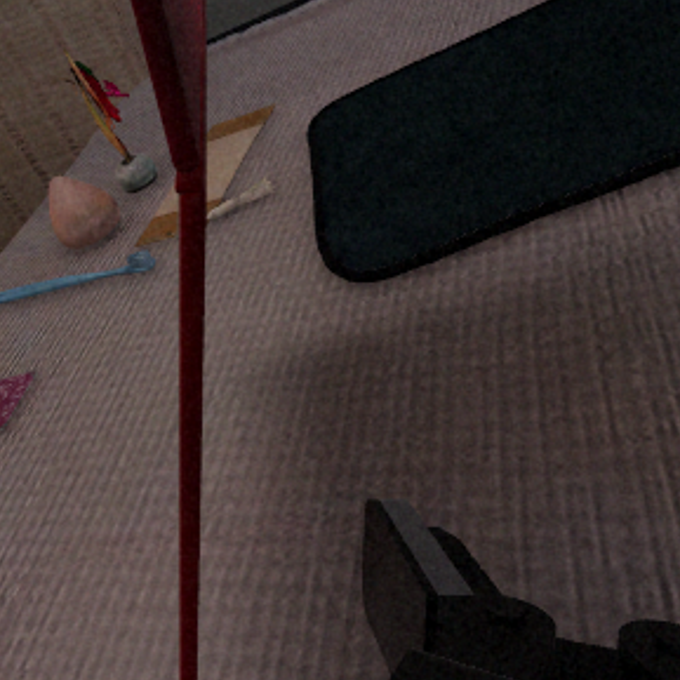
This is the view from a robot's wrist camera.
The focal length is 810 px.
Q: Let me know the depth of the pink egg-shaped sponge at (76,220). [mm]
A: I'd estimate 672 millimeters.
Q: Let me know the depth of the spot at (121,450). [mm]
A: I'd estimate 442 millimeters.
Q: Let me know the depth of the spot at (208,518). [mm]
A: I'd estimate 375 millimeters.
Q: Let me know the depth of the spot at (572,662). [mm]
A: I'd estimate 111 millimeters.
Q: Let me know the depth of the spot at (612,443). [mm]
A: I'd estimate 326 millimeters.
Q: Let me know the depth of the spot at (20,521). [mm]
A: I'd estimate 429 millimeters.
